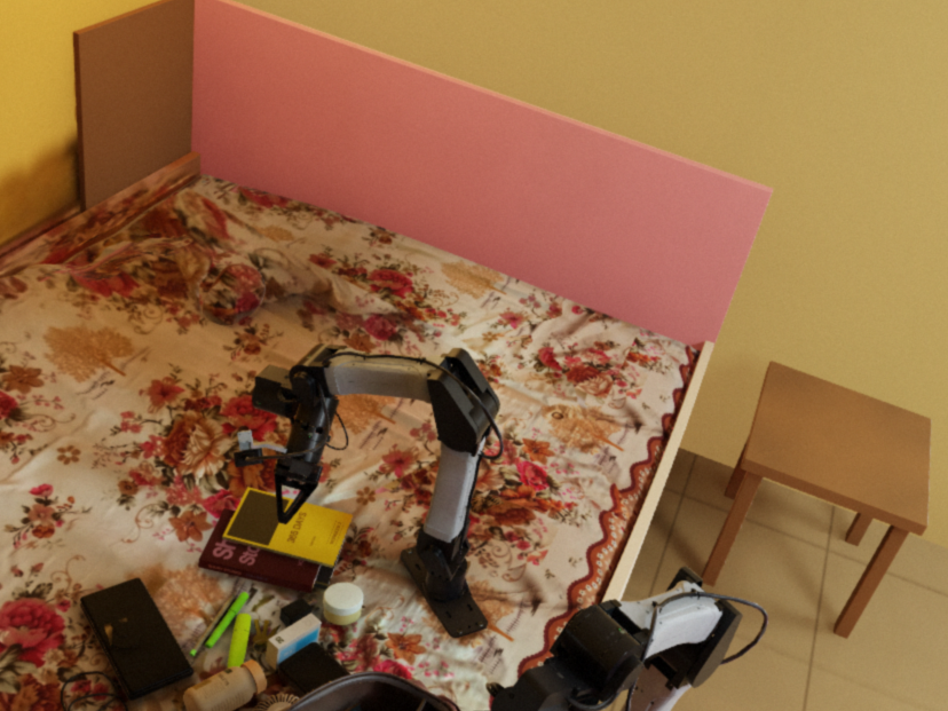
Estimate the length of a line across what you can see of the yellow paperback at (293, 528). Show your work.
Real span ≈ 18.3 cm
Endpoints: (234, 512), (342, 541)
Span in the image = √((342 - 234)² + (541 - 512)²) = 112 px
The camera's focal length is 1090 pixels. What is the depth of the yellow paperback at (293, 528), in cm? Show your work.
Depth = focal length × real span / span in the image = 1090 × 18.3 / 112 = 178.1 cm
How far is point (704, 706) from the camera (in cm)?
225.5
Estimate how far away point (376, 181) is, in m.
2.645
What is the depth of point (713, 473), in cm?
286.1
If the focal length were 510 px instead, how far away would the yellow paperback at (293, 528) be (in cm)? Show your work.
Depth = focal length × real span / span in the image = 510 × 18.3 / 112 = 83.3 cm
